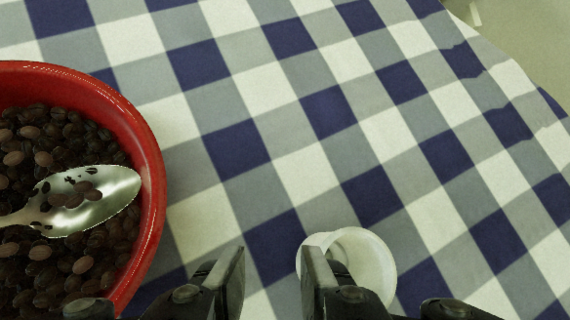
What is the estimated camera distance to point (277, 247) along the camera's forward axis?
0.208m

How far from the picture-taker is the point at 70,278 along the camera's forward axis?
15.2 cm

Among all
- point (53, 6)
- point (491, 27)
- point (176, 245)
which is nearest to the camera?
point (176, 245)

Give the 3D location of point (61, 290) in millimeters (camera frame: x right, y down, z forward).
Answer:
(-119, 69, 151)

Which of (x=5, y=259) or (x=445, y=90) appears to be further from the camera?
(x=445, y=90)

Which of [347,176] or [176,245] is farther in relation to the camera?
[347,176]

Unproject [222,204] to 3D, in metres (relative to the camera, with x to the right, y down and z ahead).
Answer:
(-0.046, 0.032, 0.208)

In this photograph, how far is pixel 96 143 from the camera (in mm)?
177

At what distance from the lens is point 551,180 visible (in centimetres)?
27.4

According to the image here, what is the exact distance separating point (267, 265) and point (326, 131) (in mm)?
117

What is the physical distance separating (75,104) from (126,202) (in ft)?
0.230

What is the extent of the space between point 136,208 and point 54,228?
0.046 m

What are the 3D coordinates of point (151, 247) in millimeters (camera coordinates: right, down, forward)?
(-66, 43, 141)

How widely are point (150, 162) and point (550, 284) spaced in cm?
32.8

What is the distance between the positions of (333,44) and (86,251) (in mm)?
251

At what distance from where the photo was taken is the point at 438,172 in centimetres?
25.2

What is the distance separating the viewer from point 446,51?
0.292 m

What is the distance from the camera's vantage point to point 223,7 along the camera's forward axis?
9.87 inches

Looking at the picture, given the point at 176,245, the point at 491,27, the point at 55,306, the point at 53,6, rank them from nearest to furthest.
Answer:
the point at 55,306 → the point at 176,245 → the point at 53,6 → the point at 491,27

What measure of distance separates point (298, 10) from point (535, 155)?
0.901 ft

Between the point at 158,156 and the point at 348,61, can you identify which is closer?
the point at 158,156

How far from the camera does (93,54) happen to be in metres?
0.216

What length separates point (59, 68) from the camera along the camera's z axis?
0.153 metres
